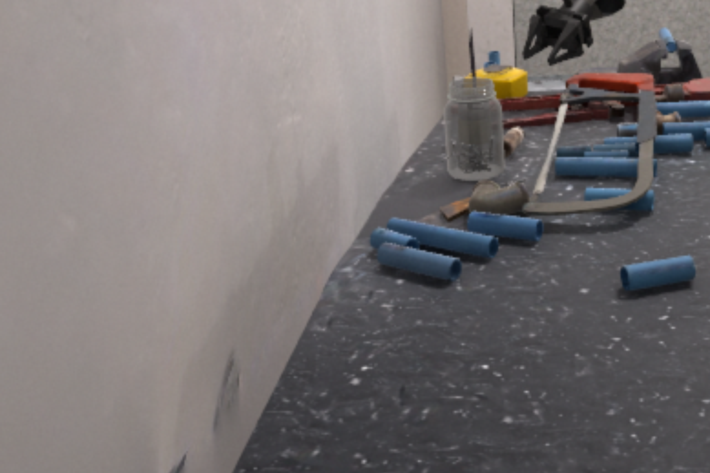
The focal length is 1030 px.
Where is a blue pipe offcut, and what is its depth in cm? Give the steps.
Position in the image: (652, 274)
Opposite edges: (620, 279), (695, 267)
Size in pixels = √((695 − 620)² + (279 − 267)²) = 76 px
Actual size ≈ 6.3 cm
Distance = focal length × actual size / size in pixels = 1030 × 6.3 / 76 = 85.4 cm
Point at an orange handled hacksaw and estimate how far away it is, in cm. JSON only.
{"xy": [645, 92], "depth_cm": 133.1}
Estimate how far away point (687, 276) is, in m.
0.87
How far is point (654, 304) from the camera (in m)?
0.85
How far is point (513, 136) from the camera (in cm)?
124.4
